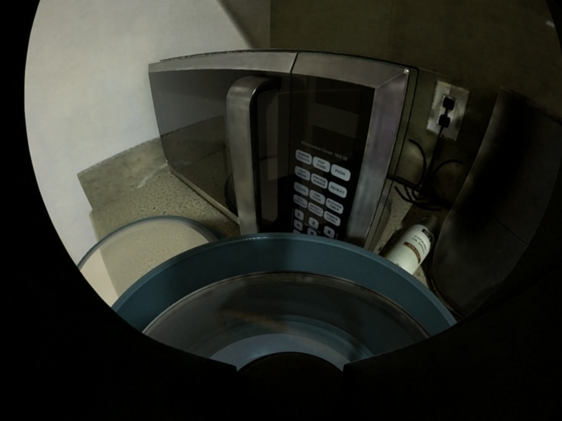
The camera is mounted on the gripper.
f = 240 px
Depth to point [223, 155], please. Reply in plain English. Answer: Looks like 30.0 cm.
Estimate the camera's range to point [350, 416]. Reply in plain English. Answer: Roughly 5.3 cm.
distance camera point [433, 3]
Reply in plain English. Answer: I'd say 26.6 cm.
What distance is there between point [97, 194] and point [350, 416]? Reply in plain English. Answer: Around 58.0 cm, point to point.
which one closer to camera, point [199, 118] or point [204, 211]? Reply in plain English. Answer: The closer one is point [199, 118].
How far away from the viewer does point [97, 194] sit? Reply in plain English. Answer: It's 42.4 cm away.
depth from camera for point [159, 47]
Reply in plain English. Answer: 38.7 cm from the camera.
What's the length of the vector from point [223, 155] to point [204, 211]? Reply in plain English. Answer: Looks like 17.2 cm.
